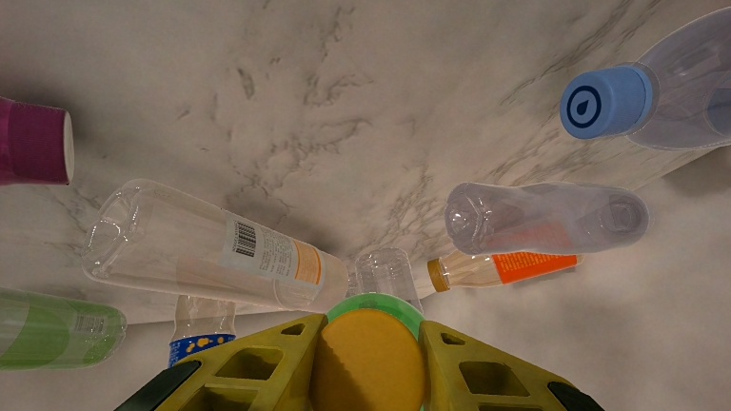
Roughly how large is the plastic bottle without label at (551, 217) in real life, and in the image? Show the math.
True span ≈ 17.0 cm
Edges: (444, 219), (649, 217)
Apparent span = √((649 - 444)² + (219 - 217)²) = 205 px
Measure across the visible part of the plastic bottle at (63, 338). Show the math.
True span ≈ 6.6 cm
Edges: (63, 296), (63, 370)
Apparent span = 370 - 296 = 74 px
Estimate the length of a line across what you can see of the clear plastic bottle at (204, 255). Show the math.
True span ≈ 5.6 cm
Edges: (197, 296), (213, 204)
Apparent span = √((213 - 197)² + (296 - 204)²) = 93 px
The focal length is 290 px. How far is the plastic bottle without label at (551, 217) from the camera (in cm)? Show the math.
Distance = focal length × true span / apparent span = 290 × 17.0 / 205 = 24.0 cm
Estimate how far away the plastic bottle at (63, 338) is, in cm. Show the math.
Distance = focal length × true span / apparent span = 290 × 6.6 / 74 = 25.9 cm
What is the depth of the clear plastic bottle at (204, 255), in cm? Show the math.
Distance = focal length × true span / apparent span = 290 × 5.6 / 93 = 17.5 cm
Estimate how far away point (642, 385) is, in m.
0.298
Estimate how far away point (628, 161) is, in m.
0.254
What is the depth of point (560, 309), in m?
0.373
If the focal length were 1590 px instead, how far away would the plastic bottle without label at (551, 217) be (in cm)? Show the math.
Distance = focal length × true span / apparent span = 1590 × 17.0 / 205 = 131.9 cm
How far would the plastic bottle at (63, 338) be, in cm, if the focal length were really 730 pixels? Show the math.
Distance = focal length × true span / apparent span = 730 × 6.6 / 74 = 65.1 cm
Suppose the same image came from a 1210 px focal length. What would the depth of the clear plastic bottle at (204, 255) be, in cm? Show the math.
Distance = focal length × true span / apparent span = 1210 × 5.6 / 93 = 72.9 cm
